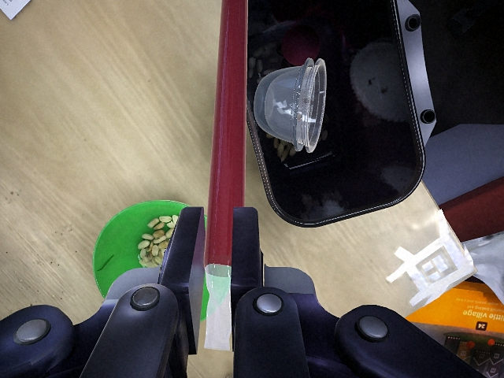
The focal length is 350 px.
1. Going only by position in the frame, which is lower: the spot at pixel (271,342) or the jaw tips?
The spot at pixel (271,342).
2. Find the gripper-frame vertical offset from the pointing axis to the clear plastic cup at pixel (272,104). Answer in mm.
Down 14 mm.
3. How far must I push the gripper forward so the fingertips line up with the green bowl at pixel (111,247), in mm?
Around 245 mm.
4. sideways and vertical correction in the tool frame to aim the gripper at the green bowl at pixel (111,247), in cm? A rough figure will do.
Left 16 cm, down 18 cm.
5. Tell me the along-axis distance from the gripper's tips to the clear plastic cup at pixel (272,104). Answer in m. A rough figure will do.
Around 0.25 m.
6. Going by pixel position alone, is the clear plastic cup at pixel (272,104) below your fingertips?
No.
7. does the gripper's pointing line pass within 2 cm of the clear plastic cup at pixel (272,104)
No.
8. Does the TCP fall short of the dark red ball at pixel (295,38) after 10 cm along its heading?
Yes.
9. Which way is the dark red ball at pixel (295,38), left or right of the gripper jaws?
Right.
